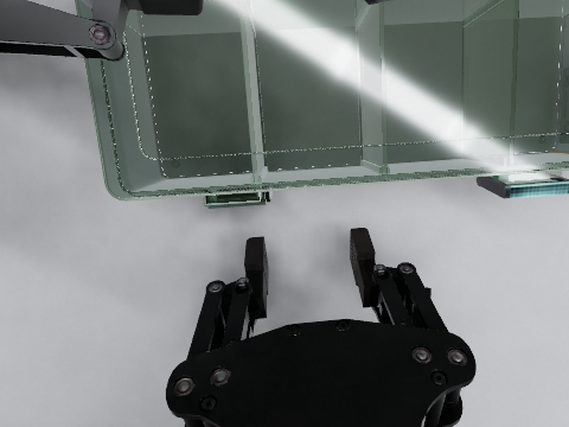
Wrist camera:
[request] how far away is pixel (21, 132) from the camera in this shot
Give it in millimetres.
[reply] I'd say 184 millimetres.
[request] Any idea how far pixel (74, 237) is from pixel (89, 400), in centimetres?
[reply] 8.6 centimetres
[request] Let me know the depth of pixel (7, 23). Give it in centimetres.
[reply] Roughly 10.3 centimetres.
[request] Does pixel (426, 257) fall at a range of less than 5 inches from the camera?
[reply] No
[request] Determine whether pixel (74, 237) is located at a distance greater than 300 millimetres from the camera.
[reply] No
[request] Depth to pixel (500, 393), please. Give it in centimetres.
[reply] That's 20.7 centimetres.
